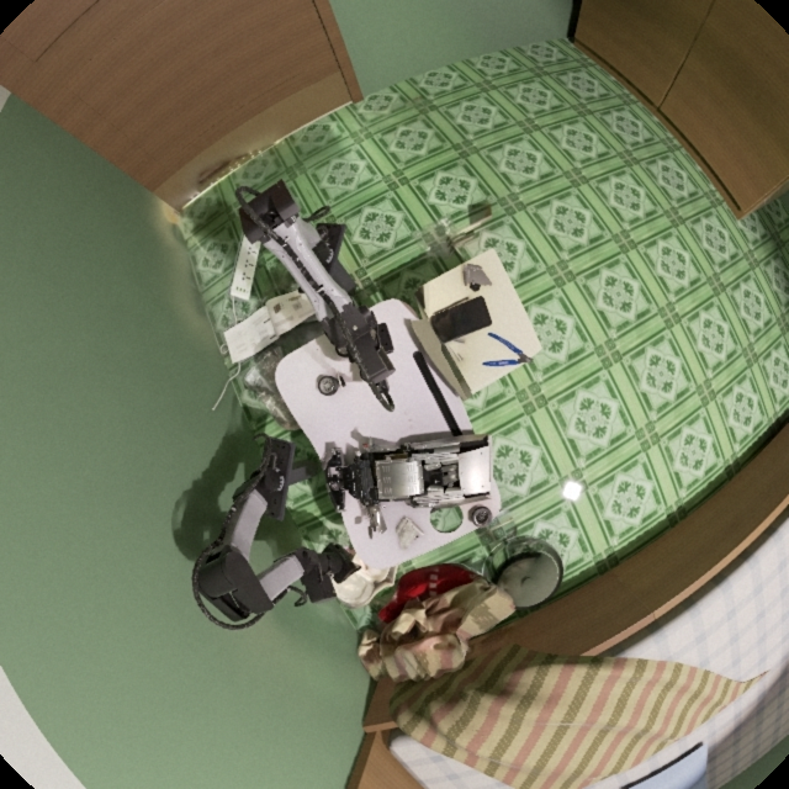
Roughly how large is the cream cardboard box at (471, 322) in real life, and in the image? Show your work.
Physical size ≈ 29.9 cm
Edge pixels: (445, 273), (500, 377)
Size in the image = sqrt((500 - 445)^2 + (377 - 273)^2) = 118 px
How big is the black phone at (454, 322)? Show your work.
Physical size ≈ 14.5 cm
Edge pixels: (434, 331), (487, 309)
Size in the image = sqrt((487 - 434)^2 + (331 - 309)^2) = 57 px
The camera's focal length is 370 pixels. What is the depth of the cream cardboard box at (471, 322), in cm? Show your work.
Distance = focal length * physical size / size in the image = 370 * 29.9 / 118 = 93.8 cm
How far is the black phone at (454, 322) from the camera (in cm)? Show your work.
Distance = focal length * physical size / size in the image = 370 * 14.5 / 57 = 94.1 cm
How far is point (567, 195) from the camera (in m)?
1.089
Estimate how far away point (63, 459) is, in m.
0.468
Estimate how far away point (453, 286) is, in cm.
89.7
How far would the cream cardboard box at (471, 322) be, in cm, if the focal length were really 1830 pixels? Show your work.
Distance = focal length * physical size / size in the image = 1830 * 29.9 / 118 = 463.7 cm
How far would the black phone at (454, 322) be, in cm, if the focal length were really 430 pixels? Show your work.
Distance = focal length * physical size / size in the image = 430 * 14.5 / 57 = 109.4 cm
